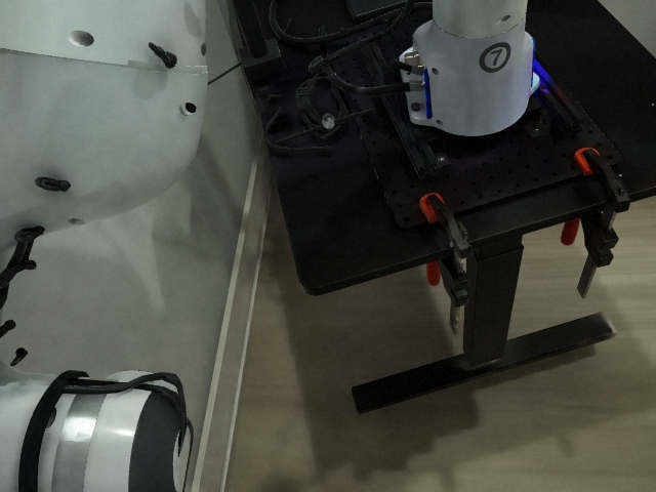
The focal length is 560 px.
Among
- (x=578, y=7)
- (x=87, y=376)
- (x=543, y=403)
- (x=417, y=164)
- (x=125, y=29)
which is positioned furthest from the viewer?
(x=543, y=403)

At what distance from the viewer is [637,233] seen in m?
1.514

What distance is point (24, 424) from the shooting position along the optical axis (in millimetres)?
345

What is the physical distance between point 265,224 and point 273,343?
40.3cm

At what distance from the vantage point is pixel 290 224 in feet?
2.558

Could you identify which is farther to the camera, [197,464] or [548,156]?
[197,464]

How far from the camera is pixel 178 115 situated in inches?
11.30

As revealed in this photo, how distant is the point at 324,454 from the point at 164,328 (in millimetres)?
504

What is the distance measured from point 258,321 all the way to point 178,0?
1.327 m

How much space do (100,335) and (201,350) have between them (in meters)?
0.405

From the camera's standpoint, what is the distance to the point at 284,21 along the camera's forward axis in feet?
3.513

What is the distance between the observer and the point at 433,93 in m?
0.736

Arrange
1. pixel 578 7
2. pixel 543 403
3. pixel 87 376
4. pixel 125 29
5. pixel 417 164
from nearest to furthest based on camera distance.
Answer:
1. pixel 125 29
2. pixel 87 376
3. pixel 417 164
4. pixel 578 7
5. pixel 543 403

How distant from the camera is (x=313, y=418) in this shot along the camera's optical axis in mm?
1369

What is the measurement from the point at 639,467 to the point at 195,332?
3.270 feet

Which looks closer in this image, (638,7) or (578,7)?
(578,7)

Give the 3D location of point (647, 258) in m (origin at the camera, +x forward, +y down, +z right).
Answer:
(1.466, 0.034, 0.836)

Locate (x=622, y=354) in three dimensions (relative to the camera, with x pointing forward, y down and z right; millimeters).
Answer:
(1335, 258, 702)

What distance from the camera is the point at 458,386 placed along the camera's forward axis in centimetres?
135.5

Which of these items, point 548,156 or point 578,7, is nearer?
point 548,156

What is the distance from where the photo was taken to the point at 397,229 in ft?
2.439

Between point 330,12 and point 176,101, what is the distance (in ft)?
2.831

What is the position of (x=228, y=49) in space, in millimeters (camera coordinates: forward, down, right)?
(1544, -541, -275)
